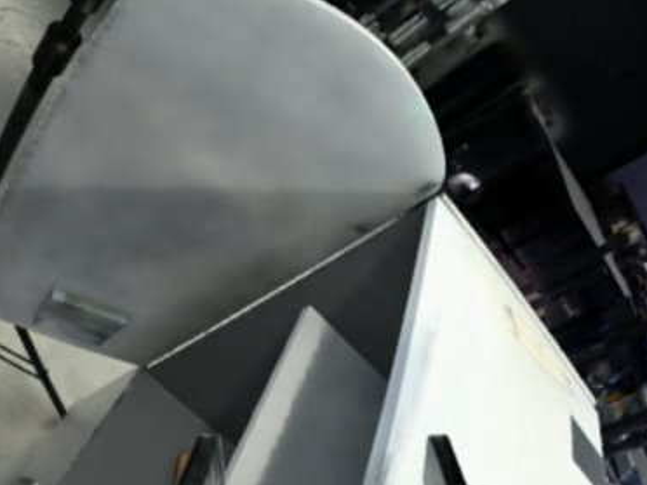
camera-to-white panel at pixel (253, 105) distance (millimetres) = 283
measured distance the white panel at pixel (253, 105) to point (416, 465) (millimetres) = 215
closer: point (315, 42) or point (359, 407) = point (315, 42)
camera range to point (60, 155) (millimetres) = 300
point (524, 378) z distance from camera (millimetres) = 327
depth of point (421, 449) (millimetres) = 204
